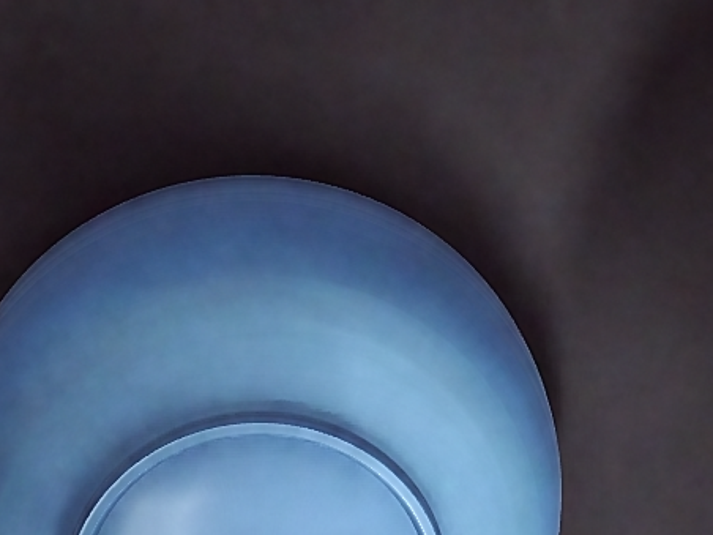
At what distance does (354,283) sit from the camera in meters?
0.16

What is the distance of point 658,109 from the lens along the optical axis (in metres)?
0.20

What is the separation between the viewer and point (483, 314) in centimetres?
17.6

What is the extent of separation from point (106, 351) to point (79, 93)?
0.06 meters

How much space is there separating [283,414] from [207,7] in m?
0.09

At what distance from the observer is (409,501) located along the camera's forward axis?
14.8cm

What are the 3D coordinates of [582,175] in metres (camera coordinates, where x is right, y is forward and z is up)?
(0.048, 0.205, 0.019)

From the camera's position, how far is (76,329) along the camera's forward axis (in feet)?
0.51

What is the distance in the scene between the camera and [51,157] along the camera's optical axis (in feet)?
0.63

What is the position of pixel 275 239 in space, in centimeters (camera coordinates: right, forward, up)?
(-1.4, 16.4, 0.5)

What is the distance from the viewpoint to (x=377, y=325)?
156mm

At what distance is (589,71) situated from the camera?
202mm
